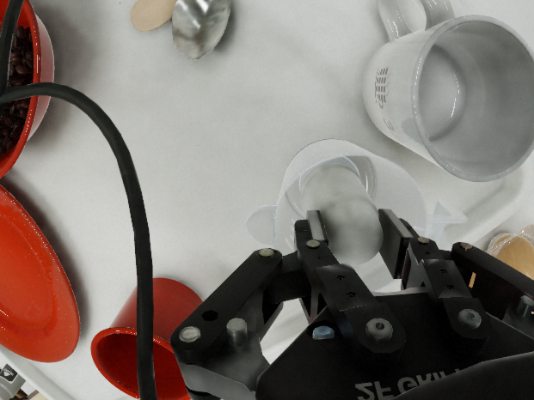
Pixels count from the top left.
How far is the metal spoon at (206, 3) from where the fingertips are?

roughly 17 cm

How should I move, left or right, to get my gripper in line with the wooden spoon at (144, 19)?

left

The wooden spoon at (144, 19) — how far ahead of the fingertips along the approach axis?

roughly 7 cm

